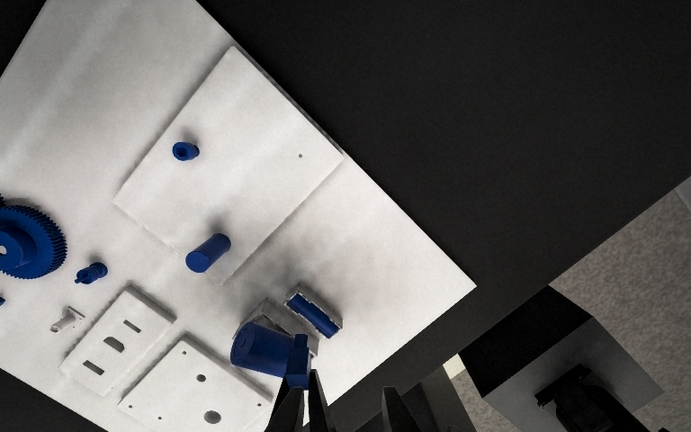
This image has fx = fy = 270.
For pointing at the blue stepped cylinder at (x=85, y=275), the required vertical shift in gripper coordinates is down.
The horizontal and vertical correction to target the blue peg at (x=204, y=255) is 0.094 meters to the left and 0.010 meters up.
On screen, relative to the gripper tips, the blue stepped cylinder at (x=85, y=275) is higher.
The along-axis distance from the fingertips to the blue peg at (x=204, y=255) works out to 0.092 meters.
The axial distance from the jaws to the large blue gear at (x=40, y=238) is 0.130 meters.
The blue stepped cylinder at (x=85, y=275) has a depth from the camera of 0.222 meters.
